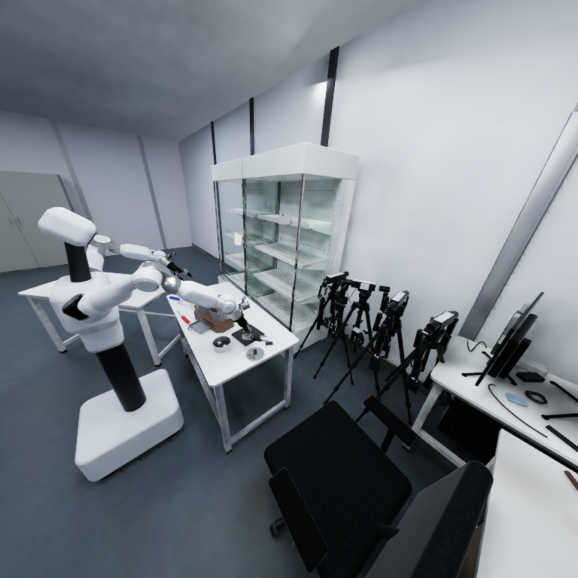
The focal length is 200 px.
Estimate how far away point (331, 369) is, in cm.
202.0
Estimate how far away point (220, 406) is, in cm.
111.5
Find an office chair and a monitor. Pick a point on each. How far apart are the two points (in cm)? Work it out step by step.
Office chair: pixel (349, 473), depth ≈ 90.4 cm
Monitor: pixel (509, 350), depth ≈ 91.3 cm
Gap in the image plane ≈ 93.7 cm
Depth gap = 91.3 − 90.4 = 0.9 cm
Total distance = √(gap in the image plane² + depth gap²) = √(93.7² + 0.9²) = 93.7 cm
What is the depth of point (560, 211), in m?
1.05
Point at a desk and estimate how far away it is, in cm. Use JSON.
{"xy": [452, 381], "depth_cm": 108.0}
